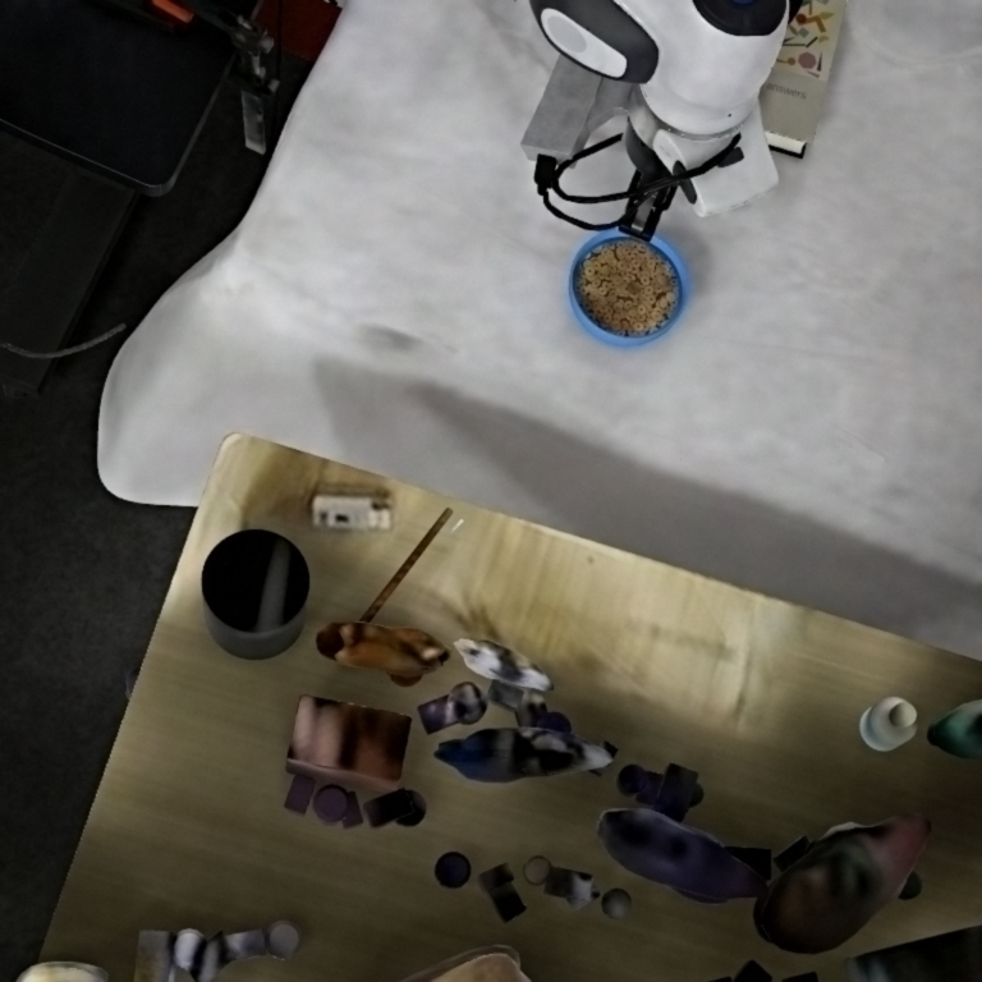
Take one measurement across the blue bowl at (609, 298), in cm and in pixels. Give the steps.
Physical span ≈ 9.9 cm
Endpoints: (569, 279), (687, 298)
Span in the image = √((687 - 569)² + (298 - 279)²) = 120 px
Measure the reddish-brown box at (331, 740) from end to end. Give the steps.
Physical span ≈ 8.2 cm
Endpoints: (291, 732), (405, 755)
Span in the image = √((405 - 291)² + (755 - 732)²) = 116 px
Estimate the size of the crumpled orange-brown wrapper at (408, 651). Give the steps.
Physical span ≈ 8.1 cm
Endpoints: (344, 644), (451, 656)
Span in the image = √((451 - 344)² + (656 - 644)²) = 108 px
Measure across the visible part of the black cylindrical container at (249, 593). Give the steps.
Physical span ≈ 7.5 cm
Endpoints: (202, 594), (308, 594)
Span in the image = 308 - 202 = 106 px
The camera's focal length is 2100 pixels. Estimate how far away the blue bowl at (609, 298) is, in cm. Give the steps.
Depth = focal length · physical span / span in the image = 2100 · 9.9 / 120 = 173.2 cm
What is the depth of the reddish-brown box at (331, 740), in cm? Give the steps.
Depth = focal length · physical span / span in the image = 2100 · 8.2 / 116 = 148.4 cm
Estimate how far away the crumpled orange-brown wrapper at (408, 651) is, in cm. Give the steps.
Depth = focal length · physical span / span in the image = 2100 · 8.1 / 108 = 157.5 cm
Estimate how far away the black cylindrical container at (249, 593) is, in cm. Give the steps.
Depth = focal length · physical span / span in the image = 2100 · 7.5 / 106 = 148.6 cm
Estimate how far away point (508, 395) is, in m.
1.754
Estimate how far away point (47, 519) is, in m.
2.390
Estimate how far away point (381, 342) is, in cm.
173.5
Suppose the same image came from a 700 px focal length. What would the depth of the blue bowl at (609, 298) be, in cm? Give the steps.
Depth = focal length · physical span / span in the image = 700 · 9.9 / 120 = 57.8 cm
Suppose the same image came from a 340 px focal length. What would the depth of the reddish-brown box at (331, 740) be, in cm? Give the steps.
Depth = focal length · physical span / span in the image = 340 · 8.2 / 116 = 24.0 cm
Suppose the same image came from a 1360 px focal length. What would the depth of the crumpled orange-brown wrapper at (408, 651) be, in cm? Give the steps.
Depth = focal length · physical span / span in the image = 1360 · 8.1 / 108 = 102.0 cm
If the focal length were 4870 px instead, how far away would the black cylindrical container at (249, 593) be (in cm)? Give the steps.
Depth = focal length · physical span / span in the image = 4870 · 7.5 / 106 = 344.6 cm
